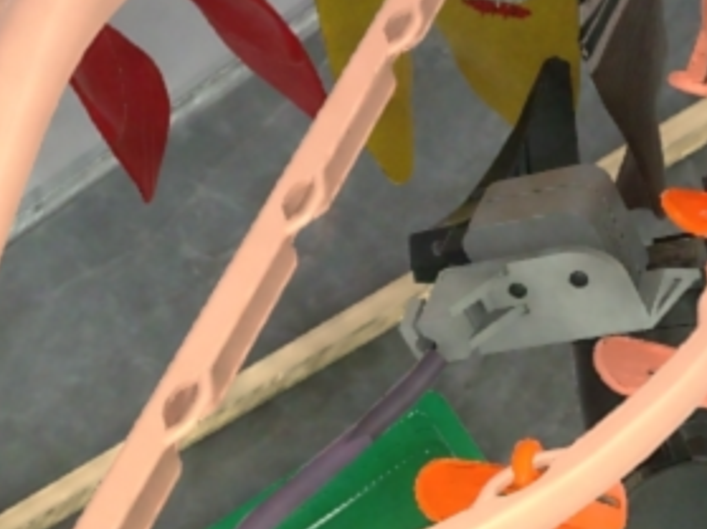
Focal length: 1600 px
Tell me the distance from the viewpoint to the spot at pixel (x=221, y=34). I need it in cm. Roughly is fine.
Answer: 77 cm.
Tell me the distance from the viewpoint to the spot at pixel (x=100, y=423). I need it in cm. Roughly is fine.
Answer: I'd estimate 91 cm.
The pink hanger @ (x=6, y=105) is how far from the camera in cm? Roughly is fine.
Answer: The depth is 35 cm.
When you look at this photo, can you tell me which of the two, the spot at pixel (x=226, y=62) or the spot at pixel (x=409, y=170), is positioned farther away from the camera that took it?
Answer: I'd go with the spot at pixel (x=226, y=62).
